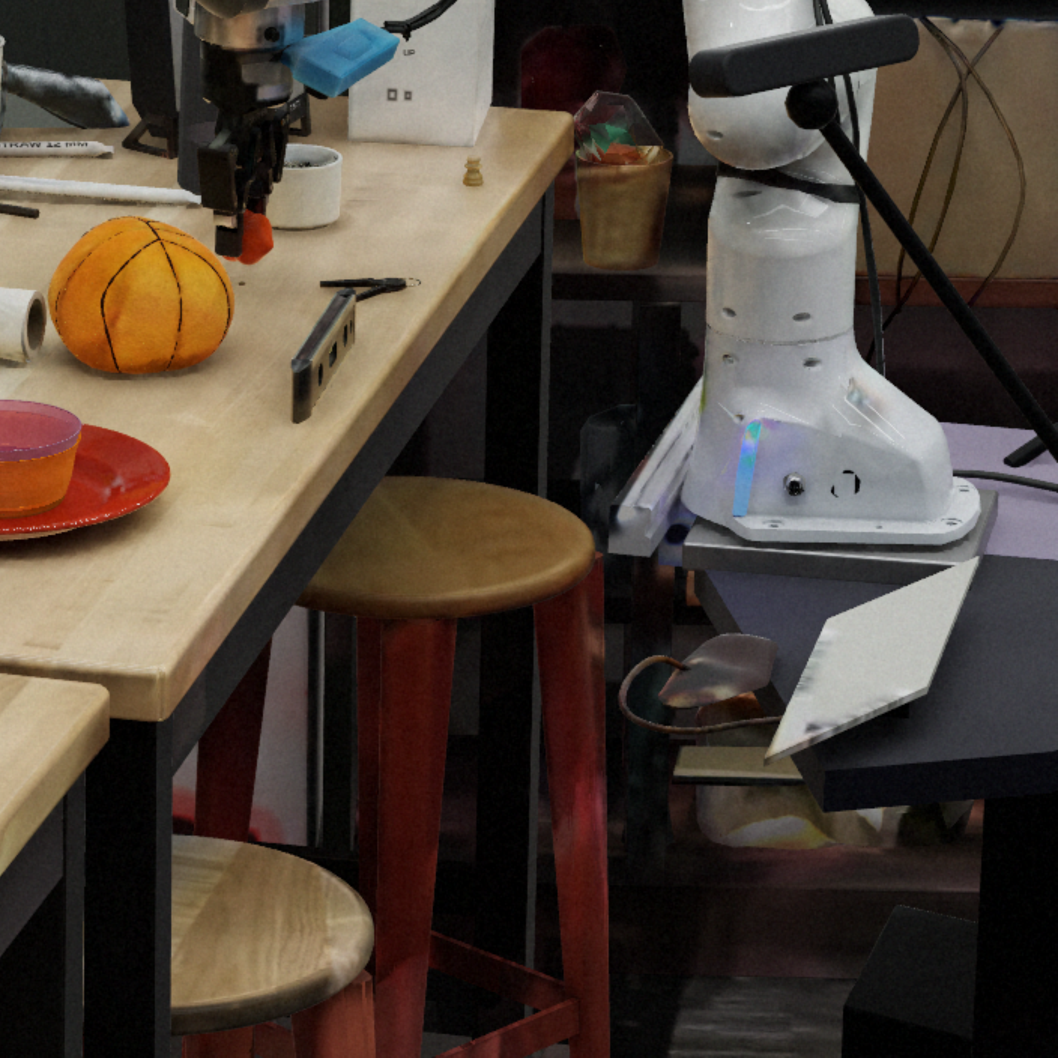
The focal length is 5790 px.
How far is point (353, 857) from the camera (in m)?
5.482
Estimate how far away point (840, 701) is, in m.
3.910
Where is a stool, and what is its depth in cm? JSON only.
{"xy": [451, 552], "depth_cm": 504.8}
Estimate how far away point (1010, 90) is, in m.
5.553
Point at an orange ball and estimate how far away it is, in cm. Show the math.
Pixel: (123, 280)
Endpoints: (64, 257), (219, 345)
Size in pixels = √((219 - 64)² + (345 - 257)²) = 178 px
True size ≈ 13.8 cm
Distance = focal length · true size / size in pixels = 5790 · 13.8 / 178 = 448.9 cm
